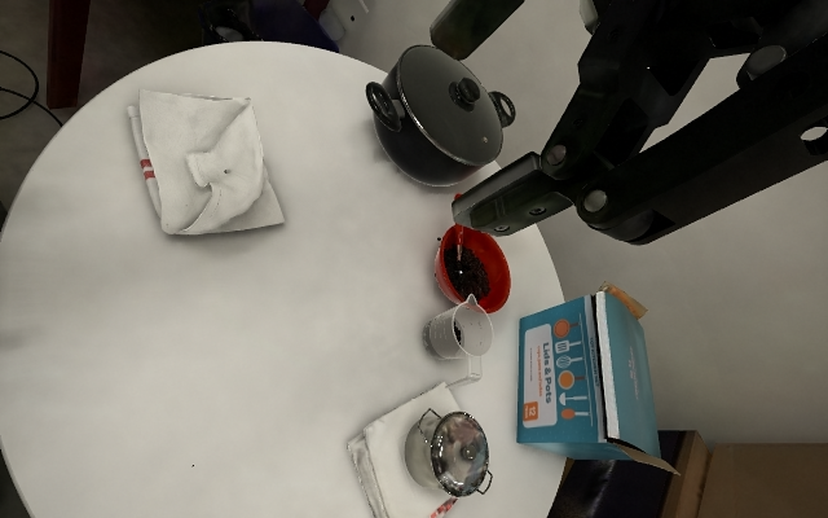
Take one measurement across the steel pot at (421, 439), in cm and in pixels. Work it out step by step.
Real span ≈ 9.9 cm
Edge pixels: (423, 486), (425, 411)
Span in pixels = sqrt((425 - 423)^2 + (486 - 411)^2) = 75 px
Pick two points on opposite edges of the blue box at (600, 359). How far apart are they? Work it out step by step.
Real span ≈ 28.9 cm
Edge pixels: (598, 459), (602, 284)
Span in pixels = sqrt((602 - 598)^2 + (459 - 284)^2) = 175 px
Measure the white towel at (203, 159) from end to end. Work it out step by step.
Real span ≈ 17.4 cm
Edge pixels: (185, 93), (223, 231)
Span in pixels = sqrt((223 - 185)^2 + (231 - 93)^2) = 143 px
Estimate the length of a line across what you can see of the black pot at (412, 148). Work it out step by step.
Real span ≈ 23.1 cm
Edge pixels: (369, 82), (454, 183)
Span in pixels = sqrt((454 - 369)^2 + (183 - 82)^2) = 132 px
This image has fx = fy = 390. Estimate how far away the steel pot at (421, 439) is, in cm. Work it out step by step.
Distance = focal length * real span / span in pixels = 390 * 9.9 / 75 = 51.5 cm
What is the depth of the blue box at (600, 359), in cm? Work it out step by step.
Distance = focal length * real span / span in pixels = 390 * 28.9 / 175 = 64.4 cm
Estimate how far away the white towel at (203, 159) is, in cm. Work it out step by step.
Distance = focal length * real span / span in pixels = 390 * 17.4 / 143 = 47.5 cm
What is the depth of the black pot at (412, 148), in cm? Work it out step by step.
Distance = focal length * real span / span in pixels = 390 * 23.1 / 132 = 68.2 cm
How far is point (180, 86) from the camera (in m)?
0.526
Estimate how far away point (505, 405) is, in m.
0.676
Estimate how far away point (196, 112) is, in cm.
48.7
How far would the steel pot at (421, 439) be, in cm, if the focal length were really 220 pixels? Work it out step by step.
Distance = focal length * real span / span in pixels = 220 * 9.9 / 75 = 29.0 cm
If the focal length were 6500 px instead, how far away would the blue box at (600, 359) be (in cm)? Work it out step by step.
Distance = focal length * real span / span in pixels = 6500 * 28.9 / 175 = 1073.4 cm
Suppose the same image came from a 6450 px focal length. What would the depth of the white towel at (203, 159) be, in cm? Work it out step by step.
Distance = focal length * real span / span in pixels = 6450 * 17.4 / 143 = 784.8 cm
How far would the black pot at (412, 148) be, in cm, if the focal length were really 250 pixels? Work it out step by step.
Distance = focal length * real span / span in pixels = 250 * 23.1 / 132 = 43.8 cm
